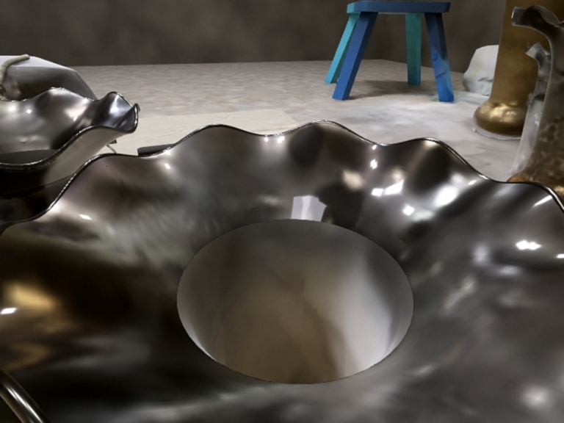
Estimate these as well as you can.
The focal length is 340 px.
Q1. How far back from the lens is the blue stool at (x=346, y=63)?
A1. 1628mm.

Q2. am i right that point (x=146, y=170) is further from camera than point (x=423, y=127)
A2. No.

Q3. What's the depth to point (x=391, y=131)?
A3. 1193mm.

